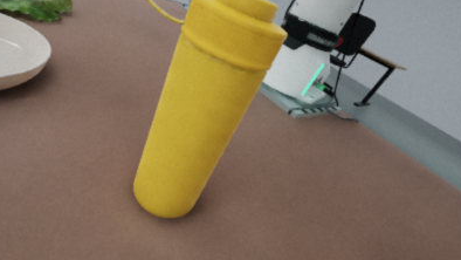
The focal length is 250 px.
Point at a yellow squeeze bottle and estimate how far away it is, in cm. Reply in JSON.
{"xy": [204, 113], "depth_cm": 15.8}
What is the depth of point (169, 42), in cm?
61.8
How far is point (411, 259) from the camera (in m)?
0.303
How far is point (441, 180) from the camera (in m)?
0.554
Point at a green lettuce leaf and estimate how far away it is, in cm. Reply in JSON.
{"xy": [43, 6], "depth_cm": 47.0}
